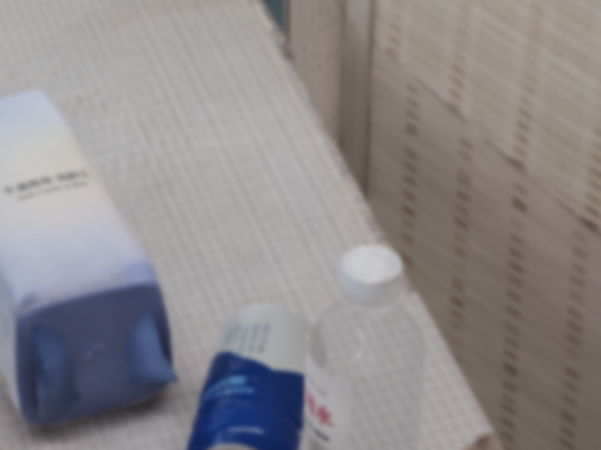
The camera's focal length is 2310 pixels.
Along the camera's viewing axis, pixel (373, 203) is 6.1 ft out.
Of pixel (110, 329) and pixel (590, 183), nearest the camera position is pixel (110, 329).
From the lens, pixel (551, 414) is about 5.8 ft away.
